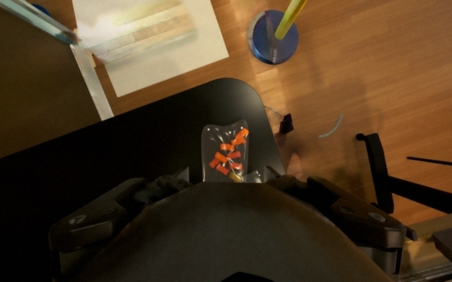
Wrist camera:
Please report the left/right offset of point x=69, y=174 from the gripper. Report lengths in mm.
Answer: left 316 mm
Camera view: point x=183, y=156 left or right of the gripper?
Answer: left
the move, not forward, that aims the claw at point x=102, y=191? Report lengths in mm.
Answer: left 253 mm, then down 74 mm
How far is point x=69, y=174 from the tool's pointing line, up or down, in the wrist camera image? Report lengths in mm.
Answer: down 37 mm
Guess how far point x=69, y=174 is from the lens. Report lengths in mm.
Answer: 281 mm
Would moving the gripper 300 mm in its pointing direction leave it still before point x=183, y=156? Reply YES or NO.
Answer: NO
